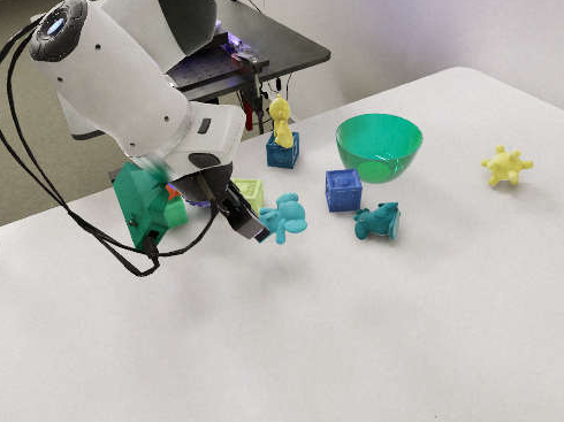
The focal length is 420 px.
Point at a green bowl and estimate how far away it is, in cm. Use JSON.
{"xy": [358, 144], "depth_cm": 83.6}
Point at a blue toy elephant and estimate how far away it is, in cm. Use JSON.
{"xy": [286, 212], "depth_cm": 60.2}
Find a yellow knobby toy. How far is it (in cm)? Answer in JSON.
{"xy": [501, 162], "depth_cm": 72.7}
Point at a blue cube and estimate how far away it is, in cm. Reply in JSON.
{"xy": [348, 185], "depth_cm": 71.8}
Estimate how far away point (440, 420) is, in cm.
48.7
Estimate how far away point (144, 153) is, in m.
0.423
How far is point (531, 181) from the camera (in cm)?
75.7
